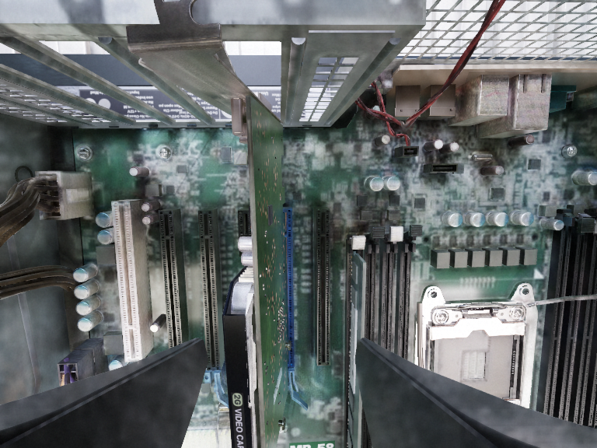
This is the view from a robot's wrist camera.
**Which of these is closer to the viewer: the graphics card @ 253,372 or the spot at 570,236?**
graphics card @ 253,372

**Out of the spot at 594,67 and the spot at 581,282, which is closer in?**
spot at 594,67

**I need to know which of the spot at 3,264 and the spot at 540,242 is farther from the camera.**
spot at 540,242

**Pick the farther one: the spot at 527,313 or the spot at 267,241.**
spot at 527,313

**Between the graphics card @ 253,372 and the spot at 267,241, what's the distance? Measure in inches. Leave out the unit.**
1.9

**So how far is the spot at 3,264 from the spot at 594,67? Measure in inches. Leave out the unit.**
11.0

**Now find how far the spot at 570,236 is from the spot at 540,242. Measure in inches. Leave out the unit.**
0.6

